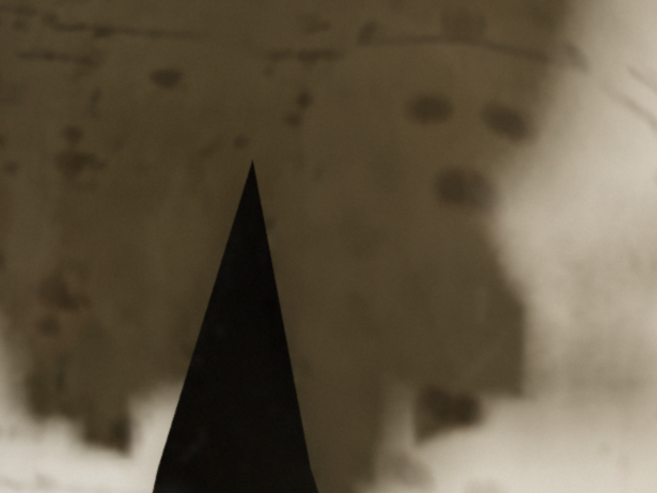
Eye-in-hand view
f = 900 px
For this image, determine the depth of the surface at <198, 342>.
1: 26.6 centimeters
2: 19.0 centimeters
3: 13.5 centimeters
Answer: 2
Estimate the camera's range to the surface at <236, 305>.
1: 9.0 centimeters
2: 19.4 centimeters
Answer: 2
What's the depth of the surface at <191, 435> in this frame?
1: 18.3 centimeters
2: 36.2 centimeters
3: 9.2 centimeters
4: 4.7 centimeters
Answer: 1
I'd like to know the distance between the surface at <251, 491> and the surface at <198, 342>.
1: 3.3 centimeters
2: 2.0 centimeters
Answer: 1
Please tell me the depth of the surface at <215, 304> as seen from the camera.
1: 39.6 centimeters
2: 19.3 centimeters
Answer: 2
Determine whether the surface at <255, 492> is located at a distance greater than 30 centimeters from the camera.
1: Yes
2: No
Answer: 2
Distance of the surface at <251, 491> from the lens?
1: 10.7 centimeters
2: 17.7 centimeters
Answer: 2
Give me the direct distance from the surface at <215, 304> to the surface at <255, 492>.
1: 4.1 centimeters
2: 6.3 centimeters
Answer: 1
